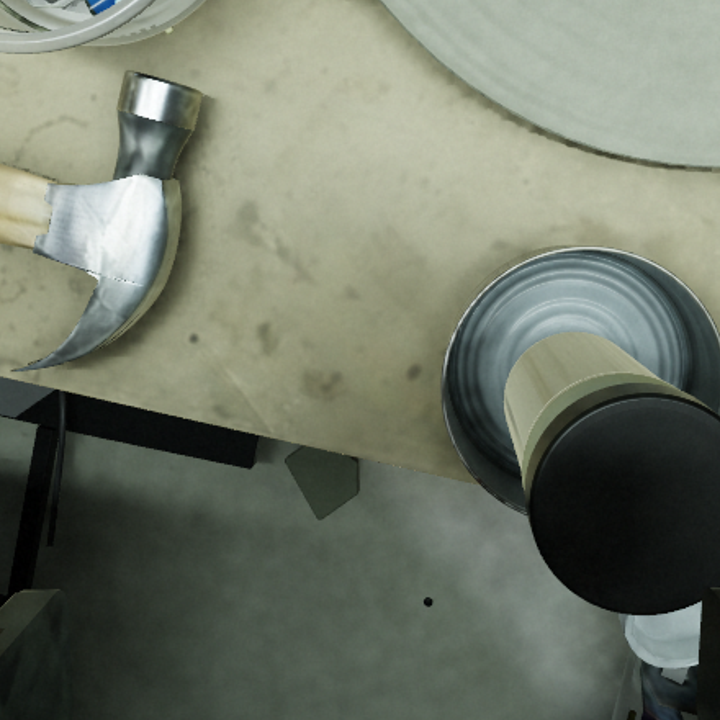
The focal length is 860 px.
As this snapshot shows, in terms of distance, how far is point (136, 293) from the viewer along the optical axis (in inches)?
10.78

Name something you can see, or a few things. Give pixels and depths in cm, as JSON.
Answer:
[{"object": "hammer", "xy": [156, 120], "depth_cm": 26.0}]

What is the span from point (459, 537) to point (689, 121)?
1.06 m

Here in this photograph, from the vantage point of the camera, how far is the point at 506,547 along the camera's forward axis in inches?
49.36

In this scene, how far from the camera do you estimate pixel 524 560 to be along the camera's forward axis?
4.114ft

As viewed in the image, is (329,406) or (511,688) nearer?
(329,406)

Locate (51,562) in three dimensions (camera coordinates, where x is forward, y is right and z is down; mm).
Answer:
(1328, -460, 302)

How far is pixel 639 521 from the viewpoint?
18.2 cm

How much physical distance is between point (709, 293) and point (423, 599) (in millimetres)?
1070

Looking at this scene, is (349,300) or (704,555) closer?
(704,555)

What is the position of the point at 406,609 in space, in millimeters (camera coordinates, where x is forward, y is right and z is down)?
(1283, 70, 370)

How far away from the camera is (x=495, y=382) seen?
0.29 metres

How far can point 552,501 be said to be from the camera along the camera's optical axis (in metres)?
0.18

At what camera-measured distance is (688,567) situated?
0.598 feet

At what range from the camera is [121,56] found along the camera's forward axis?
0.923 feet

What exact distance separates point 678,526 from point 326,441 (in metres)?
0.14

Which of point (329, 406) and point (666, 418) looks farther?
point (329, 406)

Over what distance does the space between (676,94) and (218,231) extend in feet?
0.50
